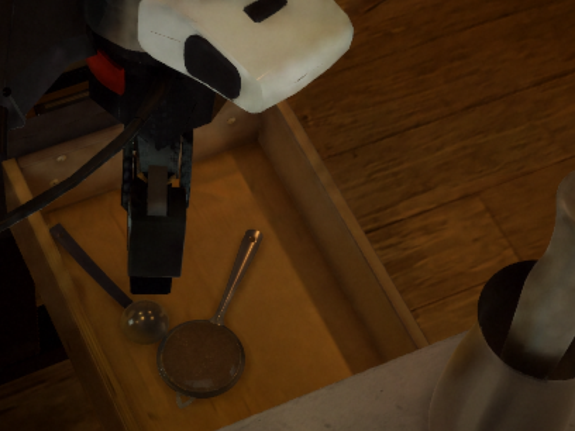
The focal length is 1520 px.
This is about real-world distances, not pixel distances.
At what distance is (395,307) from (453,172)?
3.133ft

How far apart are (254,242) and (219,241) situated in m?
0.03

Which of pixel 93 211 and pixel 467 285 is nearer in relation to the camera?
pixel 93 211

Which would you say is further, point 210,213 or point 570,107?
point 570,107

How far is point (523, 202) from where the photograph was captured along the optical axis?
7.281 feet

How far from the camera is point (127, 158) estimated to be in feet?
2.46

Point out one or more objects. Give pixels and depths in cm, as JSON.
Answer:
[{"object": "silver scoop", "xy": [148, 324], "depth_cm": 135.0}, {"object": "wooden pounder", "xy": [557, 302], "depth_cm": 82.0}, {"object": "strainer", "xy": [203, 362], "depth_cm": 133.2}]

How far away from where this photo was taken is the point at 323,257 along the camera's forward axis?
4.673ft

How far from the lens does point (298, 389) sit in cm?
134.9

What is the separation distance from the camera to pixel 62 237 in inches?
55.52

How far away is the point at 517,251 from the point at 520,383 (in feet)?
4.33

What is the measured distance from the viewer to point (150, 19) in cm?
65.1

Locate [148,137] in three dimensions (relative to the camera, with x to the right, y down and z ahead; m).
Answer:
(-0.066, -0.037, 0.720)

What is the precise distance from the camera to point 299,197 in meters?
1.43

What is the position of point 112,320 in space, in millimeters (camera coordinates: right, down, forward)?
(-158, 95, 1369)

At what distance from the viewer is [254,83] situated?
638 millimetres

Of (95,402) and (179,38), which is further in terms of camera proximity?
(95,402)

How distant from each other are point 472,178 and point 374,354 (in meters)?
0.90
